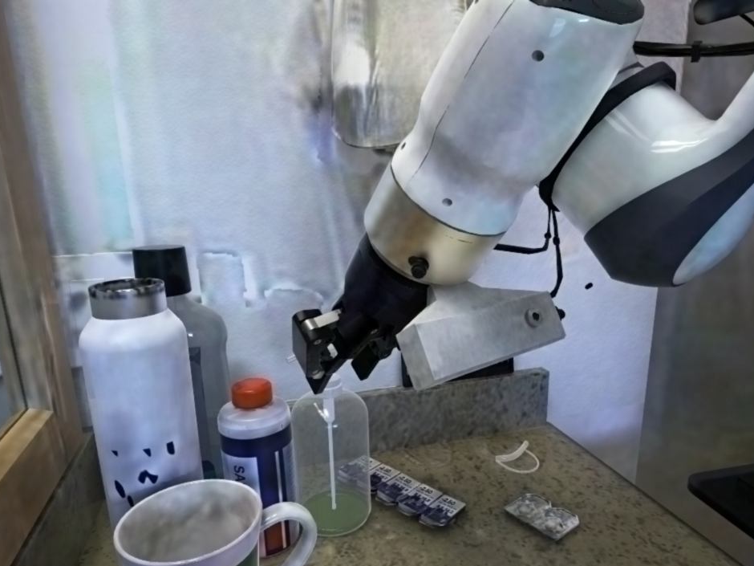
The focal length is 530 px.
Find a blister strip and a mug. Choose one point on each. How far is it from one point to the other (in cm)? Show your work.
Blister strip: pixel (432, 515), depth ≈ 50.7 cm
Mug: pixel (197, 532), depth ≈ 39.2 cm
Difference in the image plane ≈ 18.4 cm
Depth difference = 50.7 − 39.2 = 11.5 cm
Distance = √(difference in the image plane² + depth difference²) = √(18.4² + 11.5²) = 21.7 cm
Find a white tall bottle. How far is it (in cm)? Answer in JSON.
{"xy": [130, 417], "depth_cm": 37.3}
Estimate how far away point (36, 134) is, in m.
0.482
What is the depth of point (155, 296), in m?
0.379
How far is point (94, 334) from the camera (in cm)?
36.4
